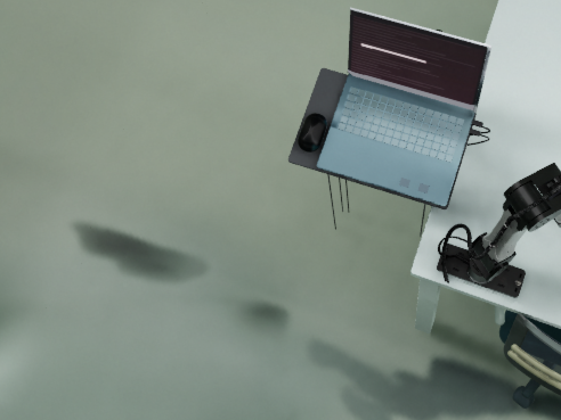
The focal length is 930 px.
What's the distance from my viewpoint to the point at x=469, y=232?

203 centimetres

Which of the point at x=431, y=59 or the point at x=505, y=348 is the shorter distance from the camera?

the point at x=431, y=59

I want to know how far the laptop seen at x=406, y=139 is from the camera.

213 centimetres

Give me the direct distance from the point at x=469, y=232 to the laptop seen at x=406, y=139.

27 centimetres

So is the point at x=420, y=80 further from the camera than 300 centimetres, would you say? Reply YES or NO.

NO

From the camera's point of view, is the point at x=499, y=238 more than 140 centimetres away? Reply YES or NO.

YES

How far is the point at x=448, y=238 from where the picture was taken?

212 centimetres

